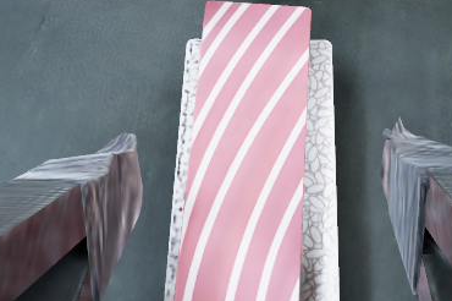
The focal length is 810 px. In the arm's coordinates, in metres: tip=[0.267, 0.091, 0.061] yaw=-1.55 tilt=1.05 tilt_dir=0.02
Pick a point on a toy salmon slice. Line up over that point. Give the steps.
Toy salmon slice: pixel (269, 78)
Going straight down, the gripper lands at: (264, 182)
Error right in the image: about 0.001 m
Error up in the image: about 0.025 m
Image right, in the arm's axes = (cos(yaw), sin(yaw)) = (cos(-1.55), sin(-1.55)) = (0.021, -1.000)
Image up, in the arm's axes = (-sin(yaw), cos(yaw)) = (1.000, 0.021)
Move = error right * image right + error up * image up = 0.001 * (0.021, -1.000) + 0.025 * (1.000, 0.021) = (0.025, 0.000) m
New position = tip + move = (0.267, 0.091) + (0.025, 0.000) = (0.292, 0.091) m
Length of the move = sqrt(0.025^2 + 0.000^2) = 0.025 m
Already lined up (within 0.02 m)? 0.025 >= 0.02, so no
